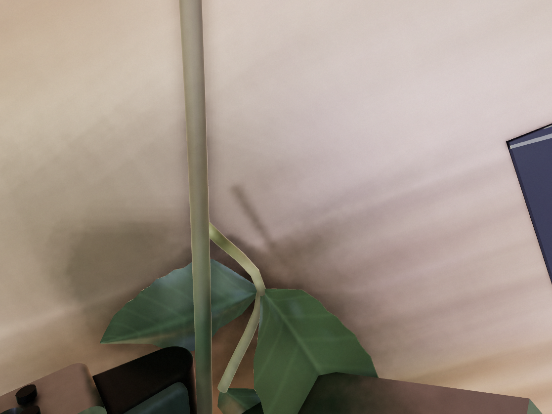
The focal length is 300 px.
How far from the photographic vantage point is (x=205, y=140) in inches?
2.74

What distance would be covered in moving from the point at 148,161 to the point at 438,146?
89mm

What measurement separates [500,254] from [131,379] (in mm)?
123

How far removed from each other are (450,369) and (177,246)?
0.396ft

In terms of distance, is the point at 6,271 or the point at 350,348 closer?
the point at 350,348

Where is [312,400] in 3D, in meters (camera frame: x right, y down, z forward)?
(0.009, 0.046, 0.073)

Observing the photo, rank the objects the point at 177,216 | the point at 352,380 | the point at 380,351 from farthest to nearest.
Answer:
the point at 380,351, the point at 177,216, the point at 352,380

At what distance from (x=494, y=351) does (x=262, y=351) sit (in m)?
0.101

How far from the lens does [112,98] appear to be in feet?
0.280

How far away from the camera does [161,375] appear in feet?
0.281

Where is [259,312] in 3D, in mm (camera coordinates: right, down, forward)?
(-5, 32, 92)

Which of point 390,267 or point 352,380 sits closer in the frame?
point 352,380

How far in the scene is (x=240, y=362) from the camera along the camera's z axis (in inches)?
4.92

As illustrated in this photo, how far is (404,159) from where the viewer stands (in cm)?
9.1

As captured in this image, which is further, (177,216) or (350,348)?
(177,216)

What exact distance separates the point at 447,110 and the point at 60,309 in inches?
5.93

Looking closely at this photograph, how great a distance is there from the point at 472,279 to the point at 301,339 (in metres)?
0.069

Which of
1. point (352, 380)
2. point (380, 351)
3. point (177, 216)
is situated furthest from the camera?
point (380, 351)

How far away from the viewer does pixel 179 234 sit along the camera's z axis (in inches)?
4.02

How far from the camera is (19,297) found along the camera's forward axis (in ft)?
0.372

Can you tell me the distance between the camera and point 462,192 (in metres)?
0.095

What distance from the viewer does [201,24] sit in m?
0.062

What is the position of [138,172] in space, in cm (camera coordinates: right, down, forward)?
(-4.3, -1.1, 9.4)
